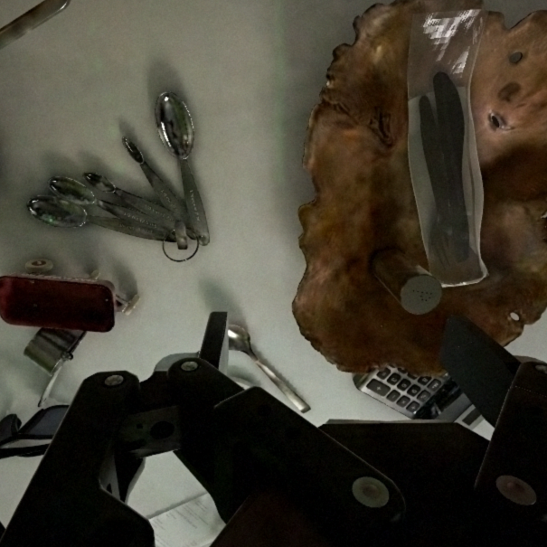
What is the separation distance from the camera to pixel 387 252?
1.192 ft

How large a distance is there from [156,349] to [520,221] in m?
0.363

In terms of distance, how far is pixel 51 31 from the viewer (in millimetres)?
307

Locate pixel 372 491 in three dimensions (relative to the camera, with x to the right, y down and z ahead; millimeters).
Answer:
(16, 36, 66)

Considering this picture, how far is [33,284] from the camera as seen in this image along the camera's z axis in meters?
0.363

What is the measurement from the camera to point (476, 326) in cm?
14.2

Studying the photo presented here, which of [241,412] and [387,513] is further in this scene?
[241,412]

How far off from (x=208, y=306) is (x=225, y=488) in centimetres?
31.9

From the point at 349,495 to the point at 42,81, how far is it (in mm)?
373

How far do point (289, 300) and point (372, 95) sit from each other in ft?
0.664

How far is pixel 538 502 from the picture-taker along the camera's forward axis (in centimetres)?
6.5

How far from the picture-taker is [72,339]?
1.229ft

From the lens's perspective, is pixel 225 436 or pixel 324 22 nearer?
pixel 225 436

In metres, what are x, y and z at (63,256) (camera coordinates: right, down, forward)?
(-0.198, -0.016, 0.380)

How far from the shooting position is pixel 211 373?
104 millimetres

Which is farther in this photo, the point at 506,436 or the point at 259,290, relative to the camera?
the point at 259,290

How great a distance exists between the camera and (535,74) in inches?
11.20
